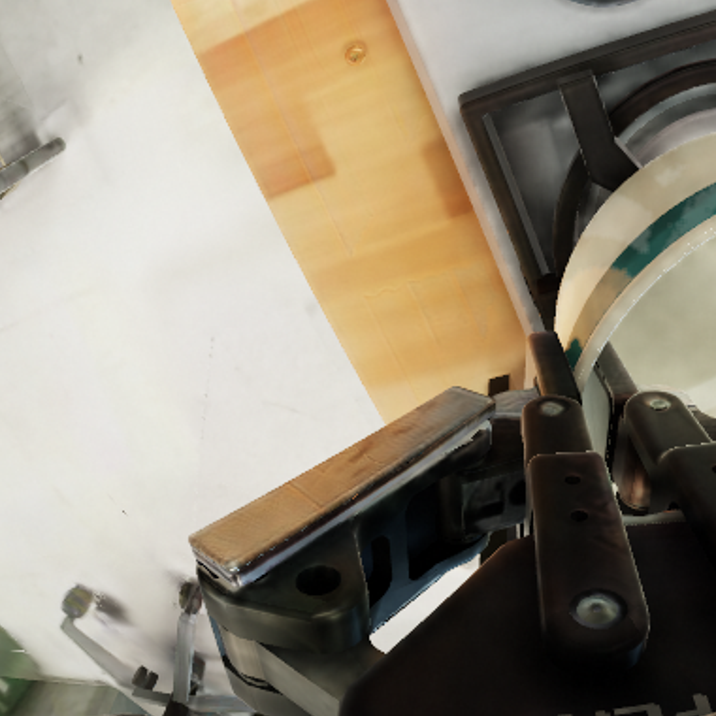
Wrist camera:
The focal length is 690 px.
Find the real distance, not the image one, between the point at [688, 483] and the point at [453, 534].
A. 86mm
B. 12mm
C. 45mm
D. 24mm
C
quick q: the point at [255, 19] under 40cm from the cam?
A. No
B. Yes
B
